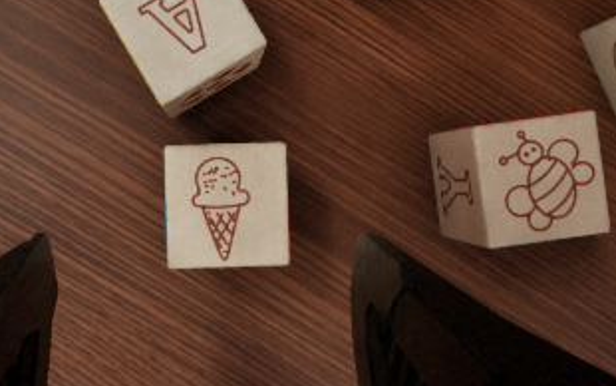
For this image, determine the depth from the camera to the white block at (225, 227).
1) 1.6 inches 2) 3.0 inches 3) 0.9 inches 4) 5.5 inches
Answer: 4
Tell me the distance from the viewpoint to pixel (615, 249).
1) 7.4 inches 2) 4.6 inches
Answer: 1
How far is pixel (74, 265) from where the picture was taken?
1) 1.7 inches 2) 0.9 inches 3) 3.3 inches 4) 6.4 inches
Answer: 4
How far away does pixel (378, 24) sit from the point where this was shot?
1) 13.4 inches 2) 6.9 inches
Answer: 2
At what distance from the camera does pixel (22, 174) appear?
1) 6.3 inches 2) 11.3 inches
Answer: 1
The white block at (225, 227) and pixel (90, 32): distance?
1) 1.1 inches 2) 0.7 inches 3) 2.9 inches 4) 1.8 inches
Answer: 3
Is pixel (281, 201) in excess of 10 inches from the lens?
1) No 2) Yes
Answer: 1
